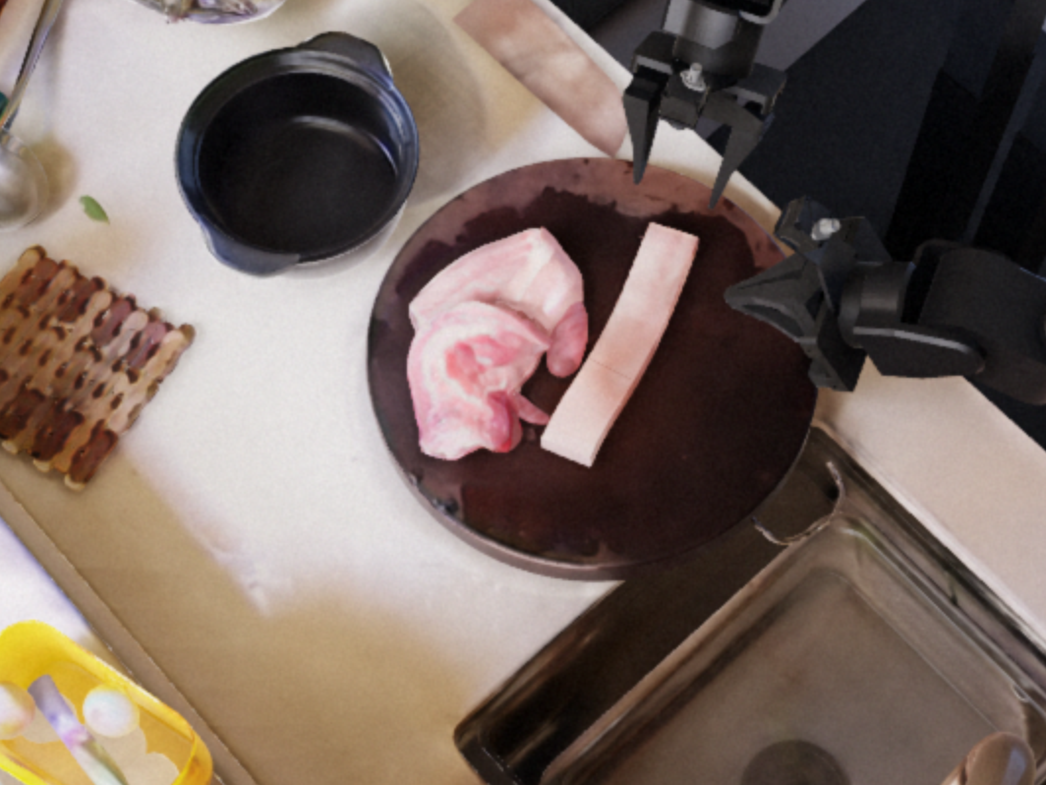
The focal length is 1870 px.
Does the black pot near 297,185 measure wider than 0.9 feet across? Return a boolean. false
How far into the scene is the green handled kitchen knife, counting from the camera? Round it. 5 feet
